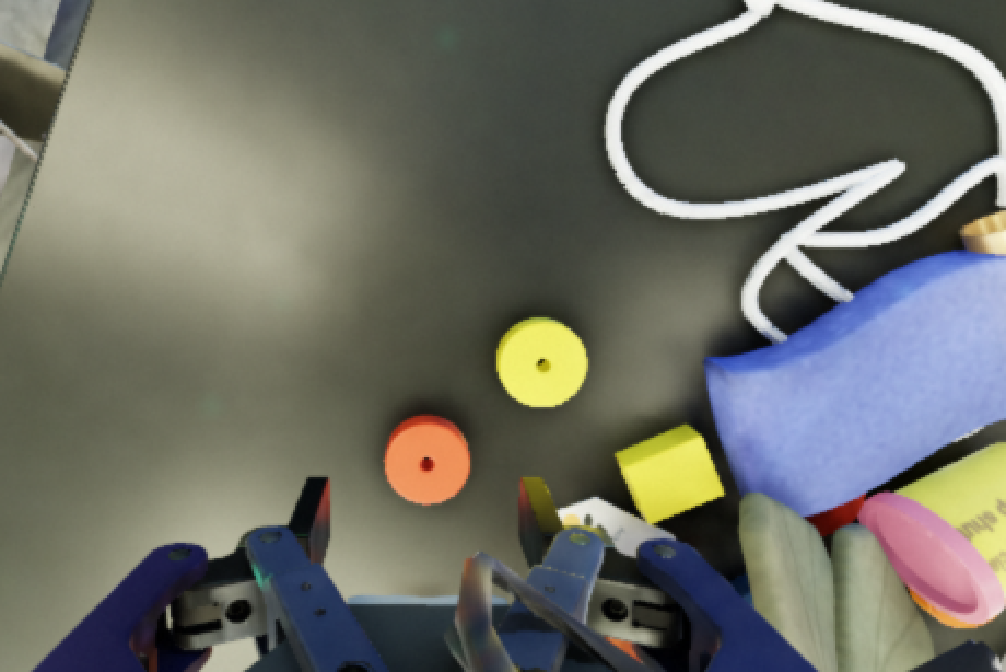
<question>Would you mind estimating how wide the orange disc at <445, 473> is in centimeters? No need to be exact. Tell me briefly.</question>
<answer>Maybe 3 cm.</answer>
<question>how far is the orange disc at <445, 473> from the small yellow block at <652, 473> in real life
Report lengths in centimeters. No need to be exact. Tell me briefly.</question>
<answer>It comes to 8 cm.</answer>
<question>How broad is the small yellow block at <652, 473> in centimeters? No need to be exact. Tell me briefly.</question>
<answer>3 cm wide.</answer>
